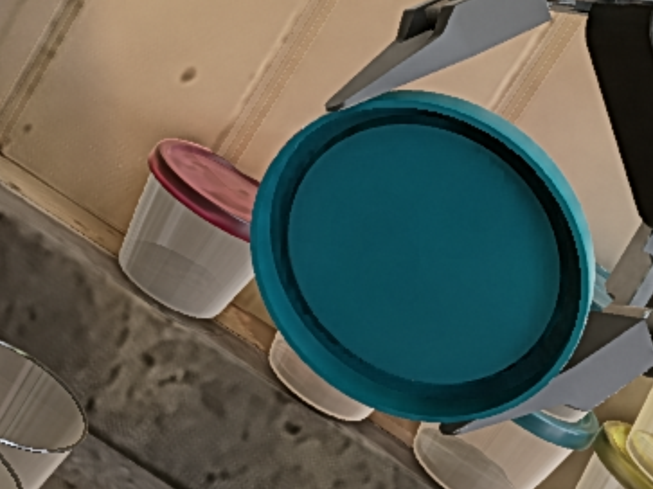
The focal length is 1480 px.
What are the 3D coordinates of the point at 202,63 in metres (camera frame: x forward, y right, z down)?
(0.736, -0.062, -0.090)

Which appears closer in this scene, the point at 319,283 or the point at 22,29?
the point at 319,283

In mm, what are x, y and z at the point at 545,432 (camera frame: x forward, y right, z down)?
(676, 99, 85)

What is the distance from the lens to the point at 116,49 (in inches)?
29.16

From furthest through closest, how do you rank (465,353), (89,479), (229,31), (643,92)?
1. (229,31)
2. (89,479)
3. (643,92)
4. (465,353)

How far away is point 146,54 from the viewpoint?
29.09 inches

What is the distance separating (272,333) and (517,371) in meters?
0.412

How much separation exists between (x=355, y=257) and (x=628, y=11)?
9.4cm

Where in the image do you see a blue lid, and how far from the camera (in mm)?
(385,204), 341 mm

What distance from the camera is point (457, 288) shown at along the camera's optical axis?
0.344m

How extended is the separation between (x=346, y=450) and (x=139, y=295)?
122 mm

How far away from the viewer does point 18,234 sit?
0.700m

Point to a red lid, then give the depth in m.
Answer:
[218, 186], 0.708 m

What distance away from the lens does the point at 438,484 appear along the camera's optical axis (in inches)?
27.82

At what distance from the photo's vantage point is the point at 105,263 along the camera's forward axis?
71.0 cm

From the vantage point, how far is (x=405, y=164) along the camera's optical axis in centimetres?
33.5

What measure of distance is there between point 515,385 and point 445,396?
0.018 metres

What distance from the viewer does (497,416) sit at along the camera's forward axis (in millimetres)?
352

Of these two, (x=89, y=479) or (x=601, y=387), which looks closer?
(x=601, y=387)
